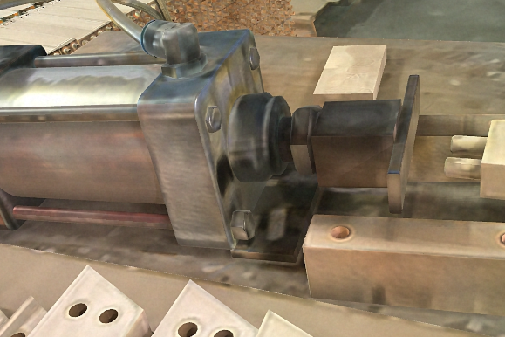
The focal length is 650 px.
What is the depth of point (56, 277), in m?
0.366
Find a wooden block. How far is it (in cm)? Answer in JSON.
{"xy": [347, 251], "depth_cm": 30.4}
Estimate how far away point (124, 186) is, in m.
0.362
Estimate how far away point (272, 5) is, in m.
1.705
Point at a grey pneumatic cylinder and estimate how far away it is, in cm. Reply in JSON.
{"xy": [208, 111], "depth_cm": 32.2}
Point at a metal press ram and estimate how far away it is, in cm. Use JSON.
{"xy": [374, 127], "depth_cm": 32.8}
